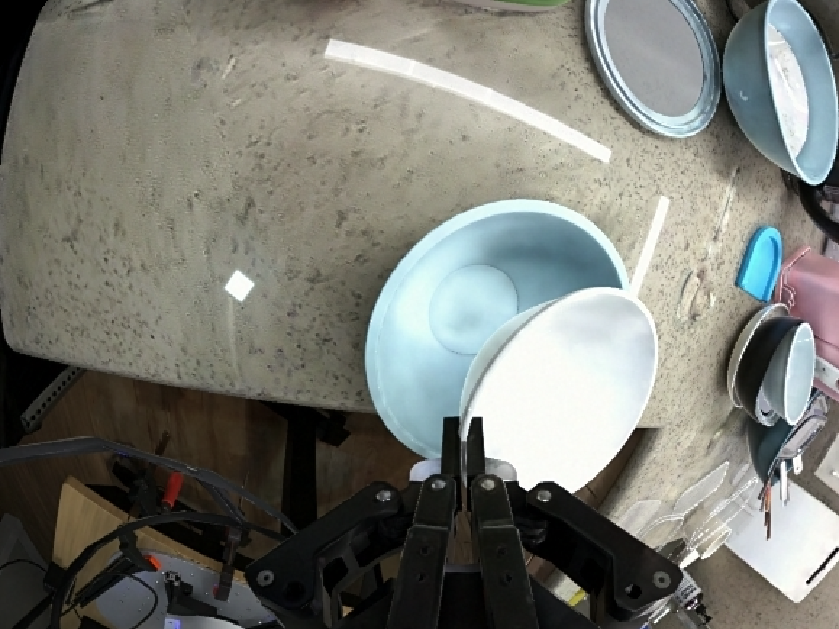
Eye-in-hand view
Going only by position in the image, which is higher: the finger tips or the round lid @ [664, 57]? the round lid @ [664, 57]
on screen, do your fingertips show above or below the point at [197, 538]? above
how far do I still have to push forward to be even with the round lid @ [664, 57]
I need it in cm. 20.6
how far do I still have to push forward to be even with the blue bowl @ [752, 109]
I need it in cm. 17.1
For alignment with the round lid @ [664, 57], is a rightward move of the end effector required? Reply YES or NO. YES
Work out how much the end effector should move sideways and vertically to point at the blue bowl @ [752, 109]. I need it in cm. right: 27.4, up: 21.0
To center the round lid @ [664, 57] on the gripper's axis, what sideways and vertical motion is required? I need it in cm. right: 19.0, up: 24.7
